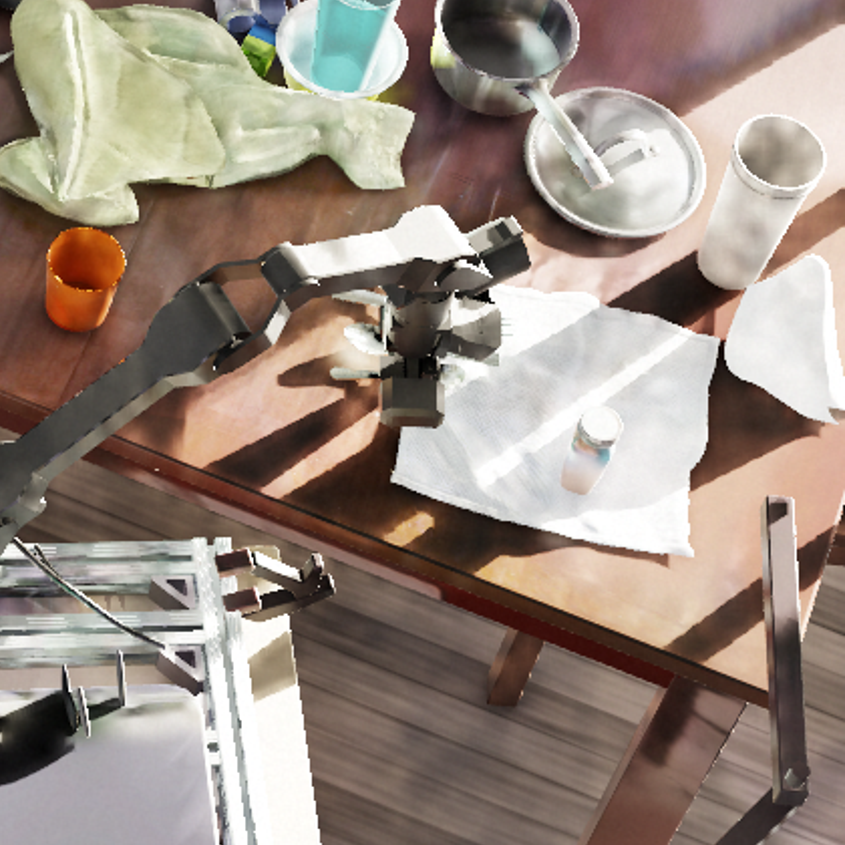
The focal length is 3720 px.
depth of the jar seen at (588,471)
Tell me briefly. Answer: Somewhere near 3.61 m.
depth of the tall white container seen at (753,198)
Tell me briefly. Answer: Somewhere near 3.69 m.
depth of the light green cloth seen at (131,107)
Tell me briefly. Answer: Somewhere near 3.78 m.
